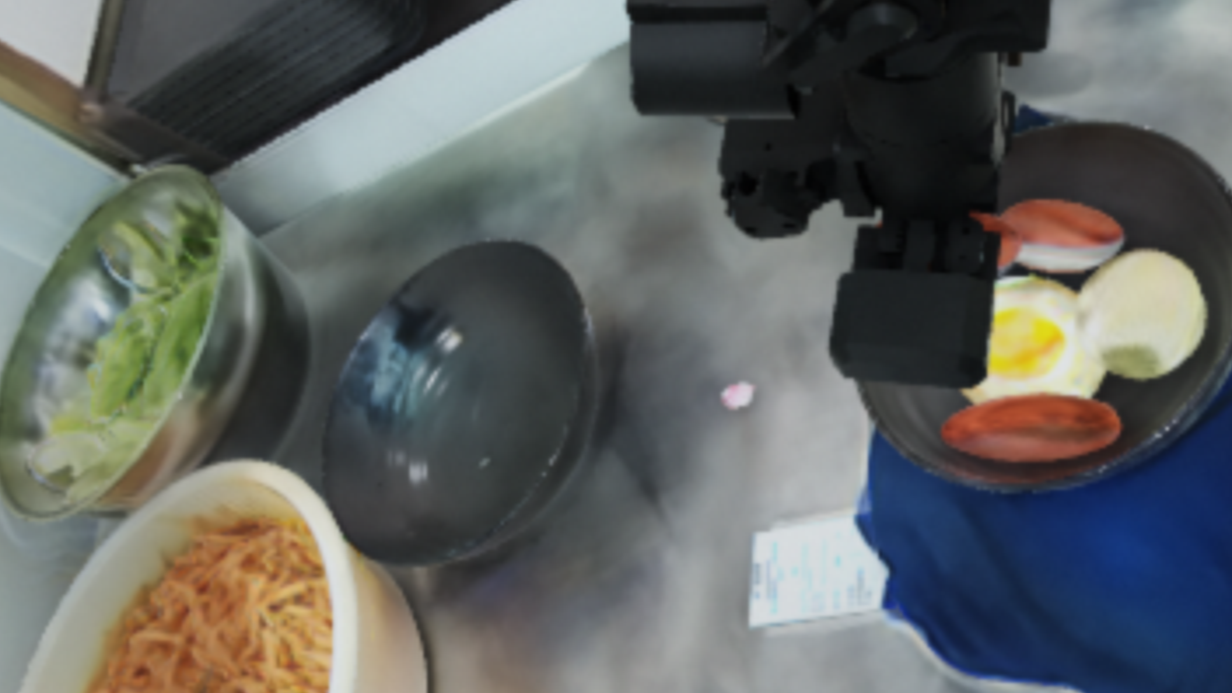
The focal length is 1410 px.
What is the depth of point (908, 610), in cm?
73.9
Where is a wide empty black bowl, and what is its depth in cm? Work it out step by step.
Location: (404, 432)
Endpoints: (385, 566), (544, 248)
Apparent span = sqrt((544 - 385)^2 + (566 - 248)^2) = 356 px
Physical span: about 23.5 cm
Depth = focal length * physical span / apparent span = 1410 * 23.5 / 356 = 93.1 cm
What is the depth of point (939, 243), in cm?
59.0
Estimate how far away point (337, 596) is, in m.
0.880
